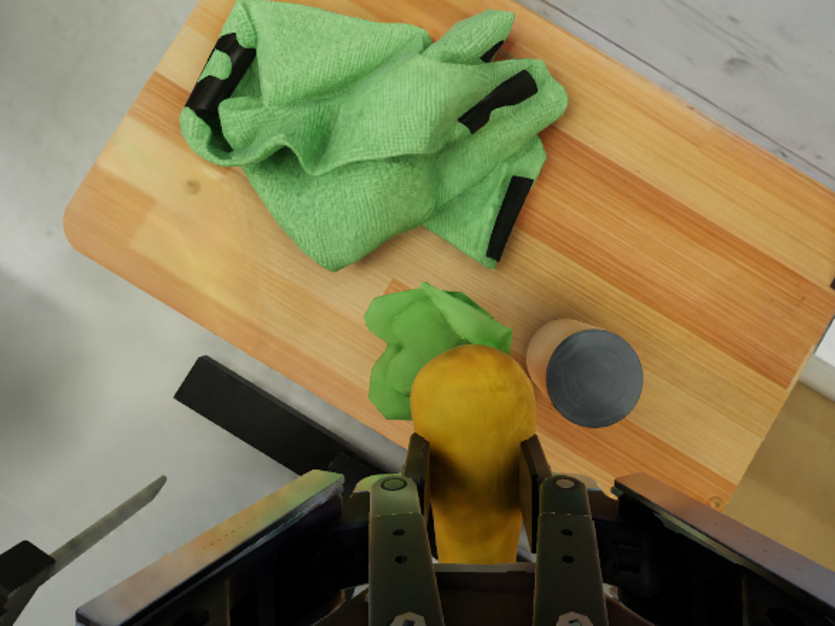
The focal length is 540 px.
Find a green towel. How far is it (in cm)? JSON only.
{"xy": [460, 155], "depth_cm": 28.5}
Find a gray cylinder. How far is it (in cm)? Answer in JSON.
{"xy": [583, 390], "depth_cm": 23.8}
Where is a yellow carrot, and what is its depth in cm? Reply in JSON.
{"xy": [437, 349], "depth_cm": 20.2}
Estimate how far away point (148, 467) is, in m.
0.849
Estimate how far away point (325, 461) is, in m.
0.829
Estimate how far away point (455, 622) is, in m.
0.093
